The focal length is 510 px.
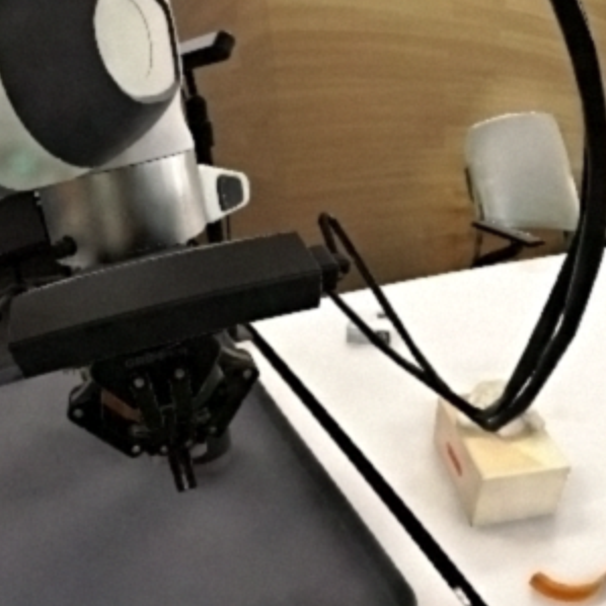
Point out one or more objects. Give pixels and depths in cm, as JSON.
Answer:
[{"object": "beige box", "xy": [511, 487], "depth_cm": 40.8}]

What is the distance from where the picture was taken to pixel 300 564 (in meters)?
0.383

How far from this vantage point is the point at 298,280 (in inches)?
8.46

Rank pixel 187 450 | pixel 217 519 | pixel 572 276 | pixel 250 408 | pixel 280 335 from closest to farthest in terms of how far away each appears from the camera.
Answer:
pixel 572 276 → pixel 187 450 → pixel 217 519 → pixel 250 408 → pixel 280 335

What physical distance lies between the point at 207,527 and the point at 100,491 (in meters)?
0.134

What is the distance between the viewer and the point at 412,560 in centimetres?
38.4

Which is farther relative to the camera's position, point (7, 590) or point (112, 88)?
point (7, 590)

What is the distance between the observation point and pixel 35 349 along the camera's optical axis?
186 mm

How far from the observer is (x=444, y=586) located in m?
0.355

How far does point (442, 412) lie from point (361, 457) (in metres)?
0.102

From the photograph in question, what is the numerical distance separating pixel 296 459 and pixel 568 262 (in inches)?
17.64

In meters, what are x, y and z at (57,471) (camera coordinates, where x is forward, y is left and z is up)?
(0.505, 0.276, -0.181)

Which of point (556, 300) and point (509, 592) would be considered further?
point (509, 592)

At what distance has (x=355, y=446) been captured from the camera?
21.53 inches

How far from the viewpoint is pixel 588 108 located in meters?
0.071

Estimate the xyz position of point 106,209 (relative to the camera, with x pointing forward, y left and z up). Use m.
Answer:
(0.231, 0.092, 0.048)

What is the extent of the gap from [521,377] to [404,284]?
876mm

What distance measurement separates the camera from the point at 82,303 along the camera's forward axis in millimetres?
199
